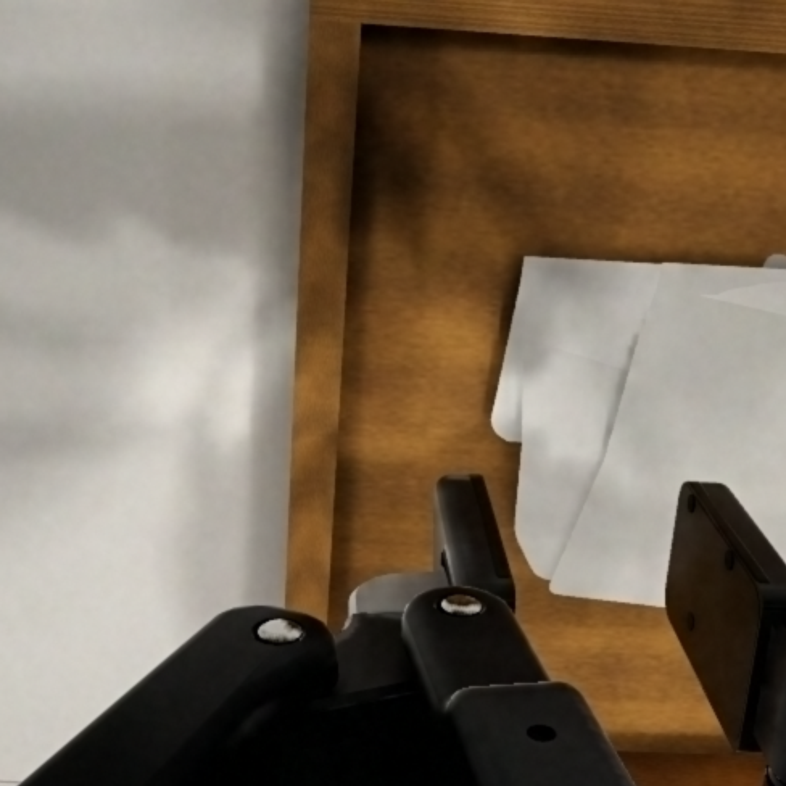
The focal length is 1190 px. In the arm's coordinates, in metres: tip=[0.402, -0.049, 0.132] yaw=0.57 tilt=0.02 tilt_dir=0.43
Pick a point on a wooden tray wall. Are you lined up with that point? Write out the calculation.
Wooden tray wall: pixel (322, 223)
Spot straight below the gripper: (525, 420)
Offset right in the image: about -0.037 m
Offset up in the image: about 0.037 m
Image right, in the arm's axes = (cos(yaw), sin(yaw)) = (cos(0.57), sin(0.57)) = (0.842, 0.540)
Image up, in the arm's axes = (-sin(yaw), cos(yaw)) = (-0.540, 0.842)
Move = offset right * image right + offset up * image up = -0.037 * (0.842, 0.540) + 0.037 * (-0.540, 0.842) = (-0.051, 0.011) m
Target = tip + move = (0.402, -0.049) + (-0.051, 0.011) = (0.351, -0.038) m
Length of the move = sqrt((-0.051)^2 + 0.011^2) = 0.052 m
Lined up (within 0.02 m)? 0.052 >= 0.02, so no
